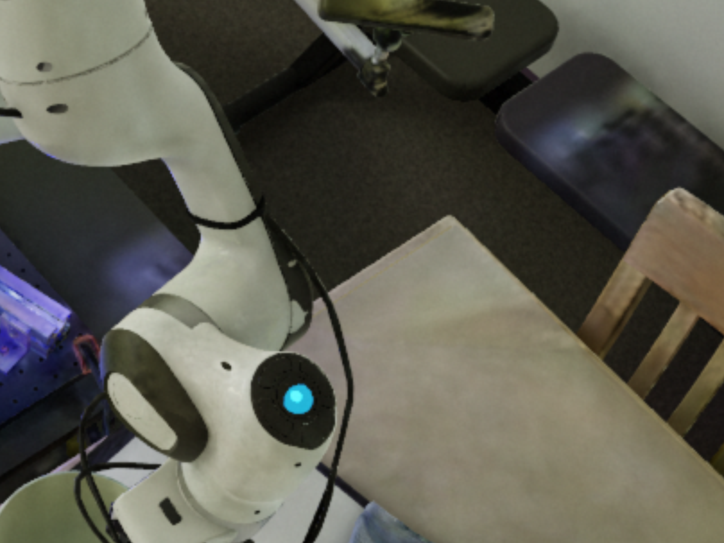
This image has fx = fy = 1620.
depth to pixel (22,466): 1.62 m.
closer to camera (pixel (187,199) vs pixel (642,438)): Pixel (187,199).
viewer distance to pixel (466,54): 2.48 m.
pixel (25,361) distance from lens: 1.67 m.
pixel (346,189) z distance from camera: 2.84 m.
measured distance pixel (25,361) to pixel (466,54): 1.05 m.
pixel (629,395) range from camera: 1.77 m.
